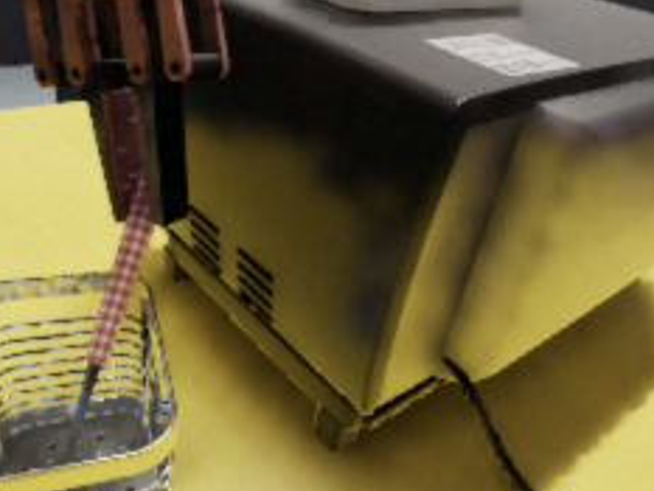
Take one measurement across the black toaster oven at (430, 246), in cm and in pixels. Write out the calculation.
True size ≈ 23.2 cm
Edge pixels: (385, 417), (495, 9)
Size in the image = √((495 - 385)² + (417 - 9)²) = 423 px
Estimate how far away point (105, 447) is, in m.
0.288
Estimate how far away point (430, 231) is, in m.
0.240
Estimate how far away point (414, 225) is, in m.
0.228
